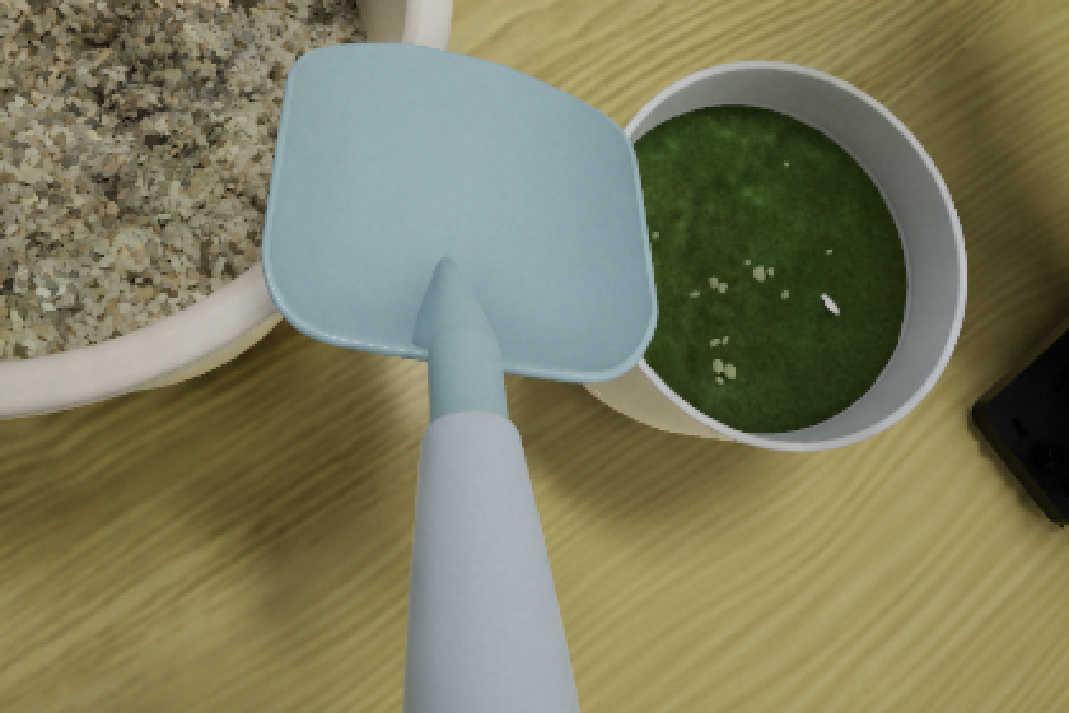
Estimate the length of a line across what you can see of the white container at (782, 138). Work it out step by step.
Physical span ≈ 13.3 cm
Edge pixels: (755, 447), (819, 71)
Span in pixels = √((819 − 755)² + (447 − 71)²) = 381 px
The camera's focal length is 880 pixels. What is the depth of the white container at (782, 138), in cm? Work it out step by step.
Depth = focal length × physical span ÷ span in pixels = 880 × 13.3 ÷ 381 = 30.7 cm
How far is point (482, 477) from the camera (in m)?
0.12
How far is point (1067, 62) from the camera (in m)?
0.47
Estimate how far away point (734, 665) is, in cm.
38.0
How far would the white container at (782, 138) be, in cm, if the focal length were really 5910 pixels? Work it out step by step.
Depth = focal length × physical span ÷ span in pixels = 5910 × 13.3 ÷ 381 = 206.3 cm
